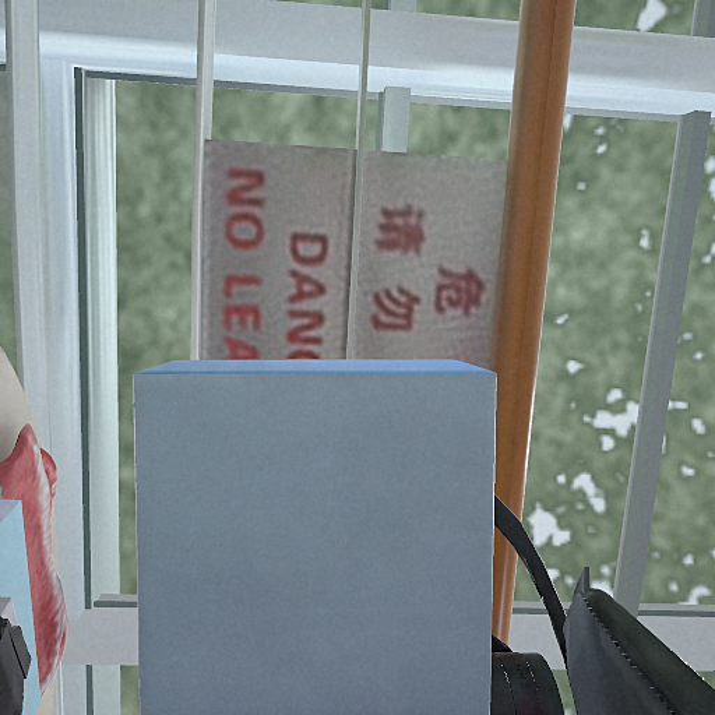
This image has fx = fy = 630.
What distance is the spot at pixel x=366, y=441 from the camera at?
Answer:
0.085 m.
Give me the range from the camera to the spot at pixel x=168, y=447.
Answer:
0.083 m.
How long would a straight line from the spot at pixel x=279, y=453 to the spot at pixel x=366, y=441 be?
Answer:
0.012 m.
If I'm looking through this camera, how far away is the spot at pixel x=488, y=564?
Answer:
0.088 m.
